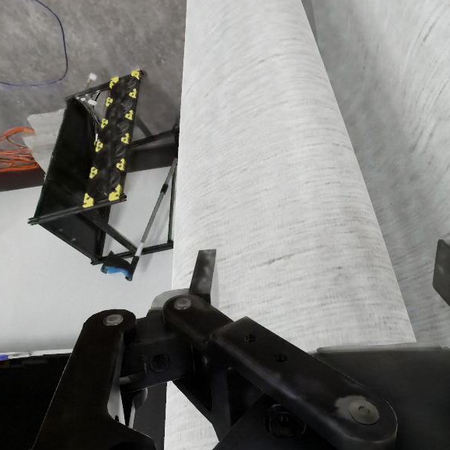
What's the move from fingertips to the spot at column 259, row 43, per gripper axis? Round it. Write numbers in words.
Two centimetres left; nine centimetres up; seventeen centimetres forward.
Relative to the gripper, is the spot at column 228, row 282 on the left? Answer yes or no.
Yes.
Is my end effector aligned on the spot at column 228, row 157 inside 3 centimetres? Answer yes or no.
No.
Is the spot at column 228, row 282 higher or lower than the gripper's aim point in the wrist camera, and by what distance? Round it. Write numbers in words.
Three centimetres down.
